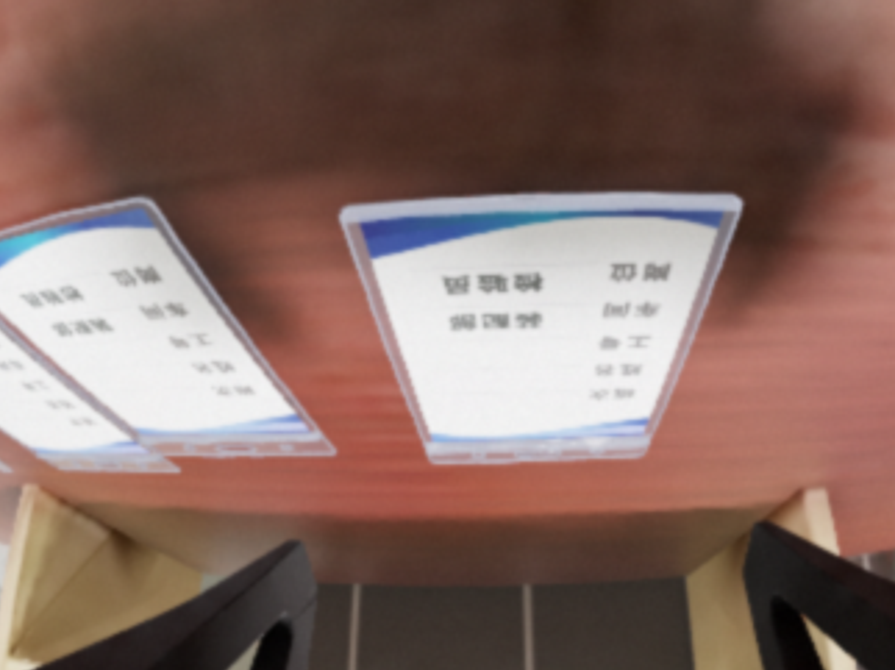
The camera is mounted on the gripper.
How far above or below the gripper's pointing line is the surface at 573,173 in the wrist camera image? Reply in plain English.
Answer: In the tool frame, the surface at 573,173's up/down displacement from the approach line is 2.7 inches up.
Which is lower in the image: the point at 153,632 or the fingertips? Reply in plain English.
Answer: The point at 153,632 is lower in the image.
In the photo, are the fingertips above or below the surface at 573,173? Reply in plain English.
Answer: In the photo, the fingertips are below the surface at 573,173.
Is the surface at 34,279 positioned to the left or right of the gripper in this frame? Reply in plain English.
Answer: To line up with the surface at 34,279, the gripper must shift left.
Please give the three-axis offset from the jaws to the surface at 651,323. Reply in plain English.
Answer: My fingers reach the surface at 651,323 once I move 1.1 inches right, 1.3 inches up and 1.5 inches forward.
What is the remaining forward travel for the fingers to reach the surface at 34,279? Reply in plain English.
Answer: Along where the gripper points, the separation between its tips and the surface at 34,279 is 0.8 inches.
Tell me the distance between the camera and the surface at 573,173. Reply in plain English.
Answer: From the lens, the surface at 573,173 is about 3.8 inches away.
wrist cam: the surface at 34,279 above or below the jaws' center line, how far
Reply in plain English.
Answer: Seen from the wrist camera, the surface at 34,279 sits off the gripper axis vertically, at 2.1 inches up.
